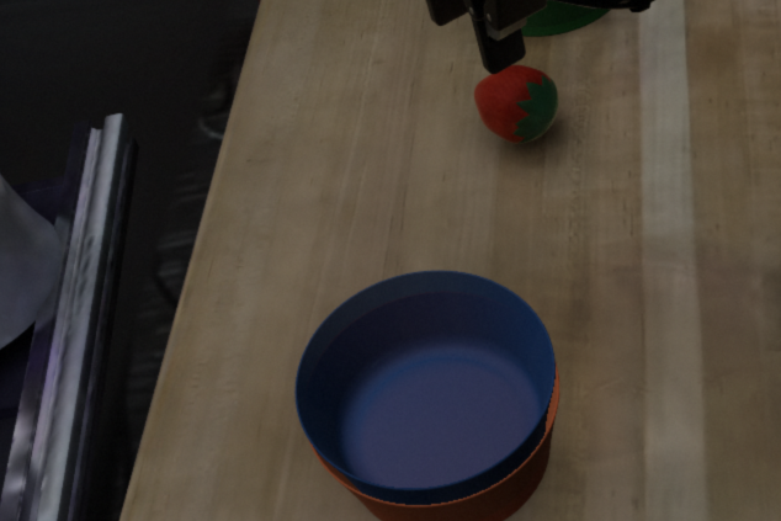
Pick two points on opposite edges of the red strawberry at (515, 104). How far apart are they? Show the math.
Actual span ≈ 4.5 cm
Edge pixels: (481, 120), (556, 87)
Span in pixels = √((556 - 481)² + (120 - 87)²) = 82 px
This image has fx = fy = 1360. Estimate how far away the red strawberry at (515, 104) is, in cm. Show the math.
Depth = focal length · actual span / span in pixels = 1360 · 4.5 / 82 = 74.6 cm
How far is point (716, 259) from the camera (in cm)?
69.2
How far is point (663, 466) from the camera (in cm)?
62.3
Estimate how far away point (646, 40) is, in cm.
81.7
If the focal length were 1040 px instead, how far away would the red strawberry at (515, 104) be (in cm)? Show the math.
Depth = focal length · actual span / span in pixels = 1040 · 4.5 / 82 = 57.1 cm
